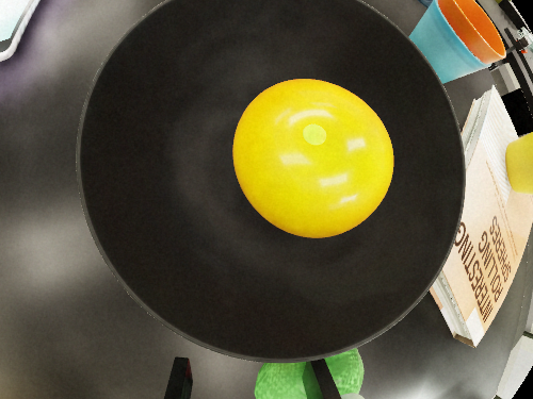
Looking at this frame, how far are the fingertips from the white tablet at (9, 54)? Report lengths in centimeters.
The gap between the jaw tips and the white tablet at (9, 54) is about 37.1 centimeters.

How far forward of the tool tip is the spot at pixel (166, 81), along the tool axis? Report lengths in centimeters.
The along-axis distance from the fingertips to the spot at pixel (166, 81) works out to 3.6 centimeters.

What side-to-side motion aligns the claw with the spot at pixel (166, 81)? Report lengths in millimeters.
The horizontal offset in the image from the tool tip to the spot at pixel (166, 81) is 43 millimeters to the left.

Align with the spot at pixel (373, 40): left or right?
Compared with the jaws, the spot at pixel (373, 40) is off to the right.

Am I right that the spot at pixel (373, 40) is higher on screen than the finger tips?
Yes.

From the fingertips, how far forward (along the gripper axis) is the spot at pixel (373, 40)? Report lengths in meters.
For the fingertips to be even with the spot at pixel (373, 40), the arm must advance 0.022 meters.

